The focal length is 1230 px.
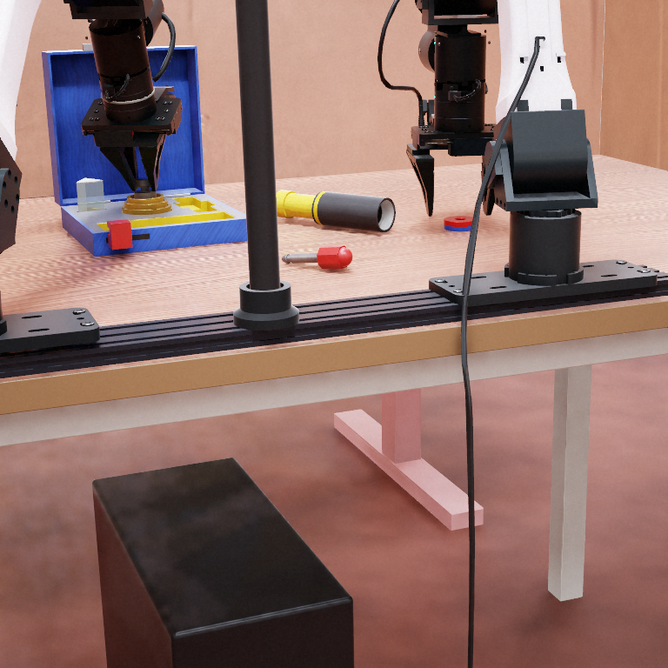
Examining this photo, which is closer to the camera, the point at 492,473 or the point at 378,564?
the point at 378,564

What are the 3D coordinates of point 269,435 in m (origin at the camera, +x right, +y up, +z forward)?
(-0.151, -0.236, 2.865)

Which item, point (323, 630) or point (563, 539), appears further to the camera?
point (563, 539)

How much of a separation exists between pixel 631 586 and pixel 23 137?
4.124ft

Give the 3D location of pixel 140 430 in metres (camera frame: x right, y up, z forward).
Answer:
(-0.458, -0.229, 2.910)

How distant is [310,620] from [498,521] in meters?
1.208

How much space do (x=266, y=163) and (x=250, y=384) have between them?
0.633 feet

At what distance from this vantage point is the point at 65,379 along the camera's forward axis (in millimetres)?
934

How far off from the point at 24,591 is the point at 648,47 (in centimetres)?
137.6

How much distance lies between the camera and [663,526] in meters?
2.353

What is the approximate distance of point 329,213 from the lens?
4.691 ft

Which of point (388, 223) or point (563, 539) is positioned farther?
point (563, 539)

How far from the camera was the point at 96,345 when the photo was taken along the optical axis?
94.9cm

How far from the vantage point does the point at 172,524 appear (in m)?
1.424

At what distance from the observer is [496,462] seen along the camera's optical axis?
267.9cm

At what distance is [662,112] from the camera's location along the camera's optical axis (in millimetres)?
1799

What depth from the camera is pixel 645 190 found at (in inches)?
65.03
